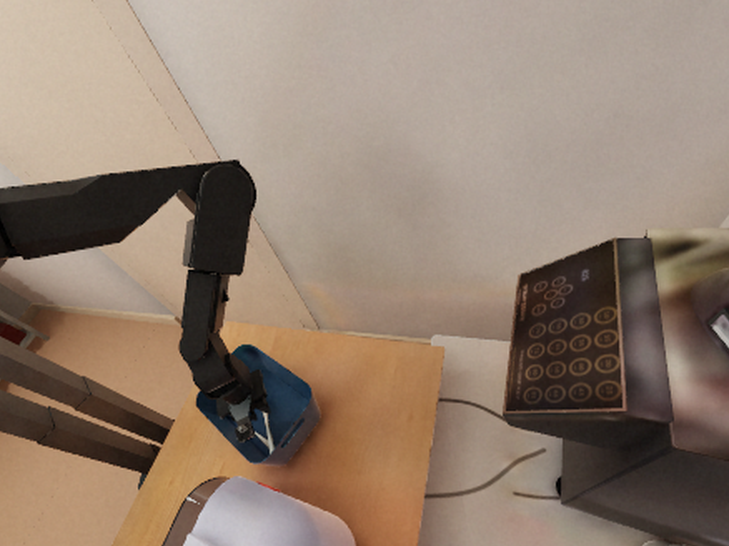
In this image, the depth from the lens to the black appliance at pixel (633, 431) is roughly 35 cm.
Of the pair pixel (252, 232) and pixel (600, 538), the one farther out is pixel (252, 232).
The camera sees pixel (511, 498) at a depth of 62 cm.
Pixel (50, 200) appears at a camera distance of 39 cm.
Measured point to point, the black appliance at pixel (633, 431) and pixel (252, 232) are 111 cm apart.
